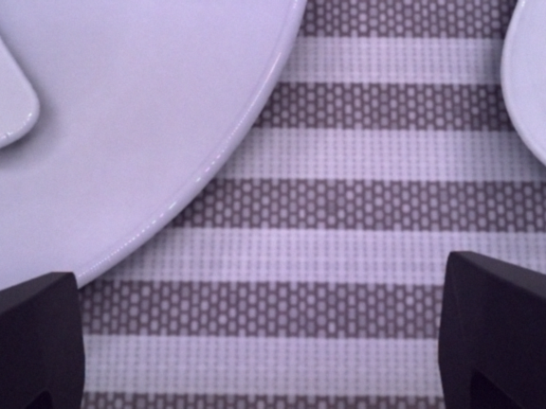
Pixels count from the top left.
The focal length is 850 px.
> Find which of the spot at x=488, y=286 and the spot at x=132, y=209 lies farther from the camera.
the spot at x=132, y=209
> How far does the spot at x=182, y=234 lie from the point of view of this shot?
17.8 centimetres
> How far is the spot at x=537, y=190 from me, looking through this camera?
18.2 centimetres
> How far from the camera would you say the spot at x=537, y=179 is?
18.2 centimetres
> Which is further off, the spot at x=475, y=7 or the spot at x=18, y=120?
the spot at x=475, y=7
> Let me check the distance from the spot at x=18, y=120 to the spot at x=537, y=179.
10.9 centimetres
